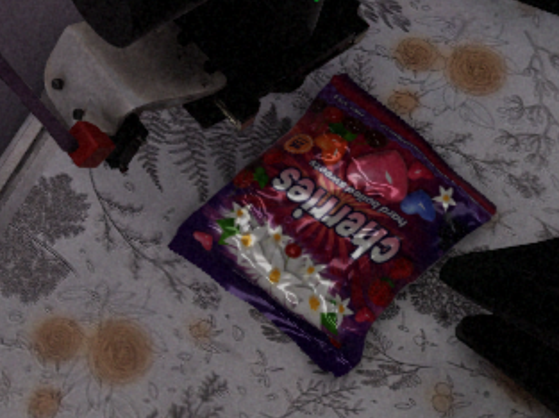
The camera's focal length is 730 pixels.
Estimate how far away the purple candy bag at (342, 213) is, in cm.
47.0
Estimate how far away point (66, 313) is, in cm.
46.6
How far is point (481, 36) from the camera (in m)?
0.510
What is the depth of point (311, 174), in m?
0.454
